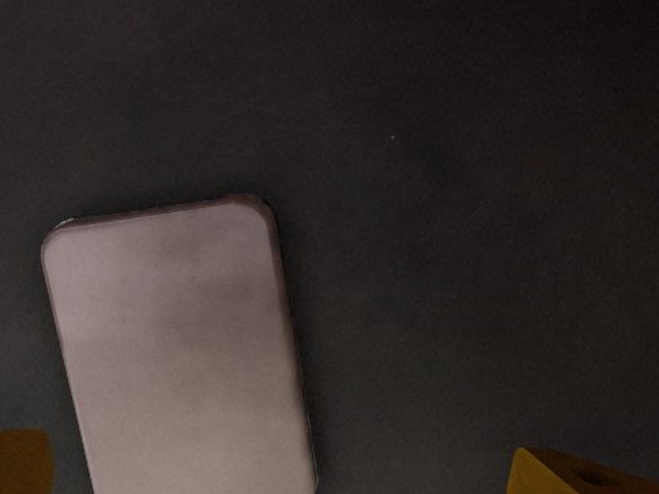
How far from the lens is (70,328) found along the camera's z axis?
0.115m

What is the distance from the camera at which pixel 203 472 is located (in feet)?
0.405

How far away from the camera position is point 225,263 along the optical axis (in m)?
0.114

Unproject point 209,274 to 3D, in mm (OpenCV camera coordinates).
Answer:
(-30, 7, 114)

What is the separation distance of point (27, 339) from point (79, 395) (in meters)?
0.022

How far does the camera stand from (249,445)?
4.83 inches

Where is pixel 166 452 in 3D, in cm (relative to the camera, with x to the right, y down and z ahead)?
(-4.3, 5.4, 12.2)

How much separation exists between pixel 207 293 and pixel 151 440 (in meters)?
0.043

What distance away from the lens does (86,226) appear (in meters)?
0.111

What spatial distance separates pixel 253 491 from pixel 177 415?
2.9 centimetres

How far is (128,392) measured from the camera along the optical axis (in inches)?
4.67

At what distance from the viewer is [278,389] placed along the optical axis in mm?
120

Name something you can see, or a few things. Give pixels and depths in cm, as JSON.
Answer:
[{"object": "flat rounded slab", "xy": [222, 437], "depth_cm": 12.2}]

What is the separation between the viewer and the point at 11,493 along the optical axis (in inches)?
2.98

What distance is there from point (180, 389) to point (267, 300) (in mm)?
33
